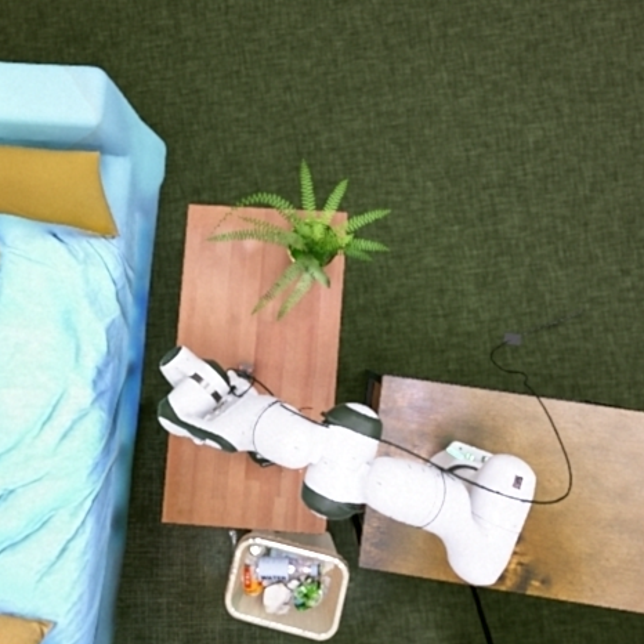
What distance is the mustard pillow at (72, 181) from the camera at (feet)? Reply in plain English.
4.9 feet from the camera.
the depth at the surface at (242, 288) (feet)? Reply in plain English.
5.3 feet, roughly.
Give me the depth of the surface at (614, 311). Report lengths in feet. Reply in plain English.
The surface at (614, 311) sits about 6.9 feet away.
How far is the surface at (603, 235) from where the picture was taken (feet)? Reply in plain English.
7.0 feet, roughly.
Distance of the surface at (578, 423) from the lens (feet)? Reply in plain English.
Around 5.0 feet.
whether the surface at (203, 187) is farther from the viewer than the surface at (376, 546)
Yes.
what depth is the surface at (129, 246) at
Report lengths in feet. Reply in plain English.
That's 5.8 feet.
